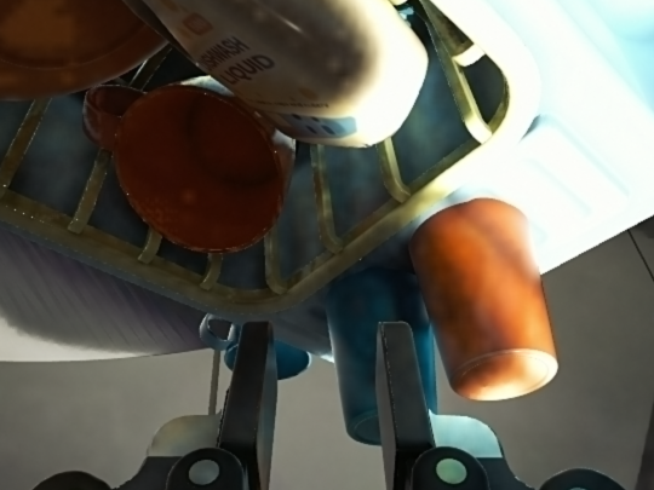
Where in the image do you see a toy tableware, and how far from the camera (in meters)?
(210, 201), 0.216 meters

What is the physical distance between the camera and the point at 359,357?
188 millimetres

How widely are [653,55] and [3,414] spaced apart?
31.11 inches

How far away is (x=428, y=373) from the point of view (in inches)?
7.39

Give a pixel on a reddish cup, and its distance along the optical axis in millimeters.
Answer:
[458, 275], 168 millimeters

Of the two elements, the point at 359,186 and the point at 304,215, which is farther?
the point at 304,215

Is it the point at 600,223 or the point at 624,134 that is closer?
the point at 624,134

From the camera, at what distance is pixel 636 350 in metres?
1.35

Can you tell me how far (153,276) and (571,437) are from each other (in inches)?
43.15

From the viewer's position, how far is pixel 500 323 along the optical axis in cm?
15.5

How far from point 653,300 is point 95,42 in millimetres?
1666

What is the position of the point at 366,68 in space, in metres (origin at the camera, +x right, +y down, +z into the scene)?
(0.009, -0.038, 0.123)

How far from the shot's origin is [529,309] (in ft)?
0.52

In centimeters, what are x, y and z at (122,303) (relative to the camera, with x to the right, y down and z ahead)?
(-14.2, 4.1, 39.1)

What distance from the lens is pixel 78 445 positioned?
0.72 m

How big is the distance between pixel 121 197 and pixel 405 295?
0.11 m

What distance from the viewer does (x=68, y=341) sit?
1.395ft

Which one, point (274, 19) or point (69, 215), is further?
point (69, 215)

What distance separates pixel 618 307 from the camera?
1.43 m

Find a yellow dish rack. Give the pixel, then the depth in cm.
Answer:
(488, 29), 13.4 cm
